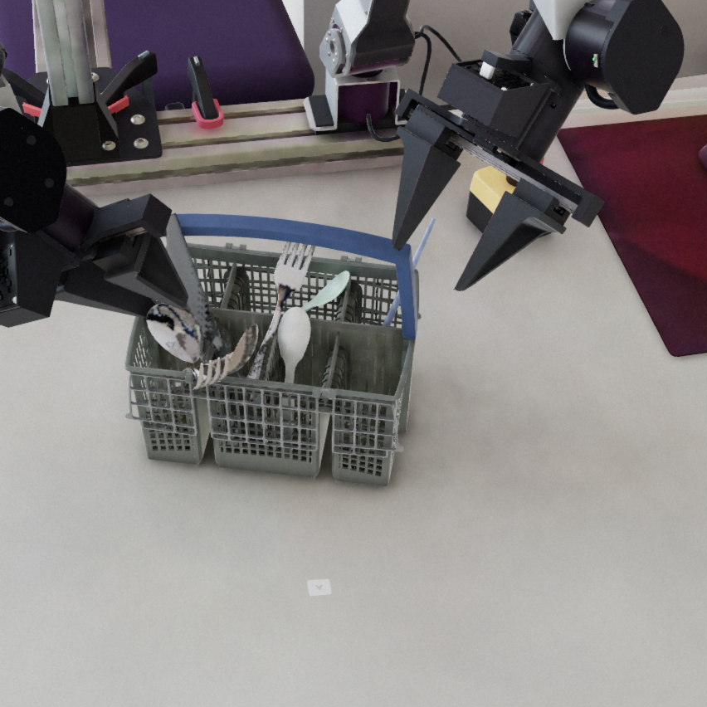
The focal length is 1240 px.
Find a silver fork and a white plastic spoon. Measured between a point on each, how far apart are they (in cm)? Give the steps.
Silver fork: at (283, 273), depth: about 101.3 cm
White plastic spoon: at (289, 343), depth: about 100.7 cm
Gap across the image: about 5.8 cm
Depth gap = 101.3 - 100.7 = 0.6 cm
Distance = sqrt(gap across the image^2 + depth gap^2) = sqrt(5.8^2 + 0.6^2) = 5.8 cm
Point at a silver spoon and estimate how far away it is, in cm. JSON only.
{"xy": [188, 341], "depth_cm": 91.9}
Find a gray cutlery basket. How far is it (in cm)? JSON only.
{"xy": [333, 369], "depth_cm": 100.7}
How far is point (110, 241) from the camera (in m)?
0.82
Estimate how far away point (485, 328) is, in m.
1.18
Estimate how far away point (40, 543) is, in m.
0.99
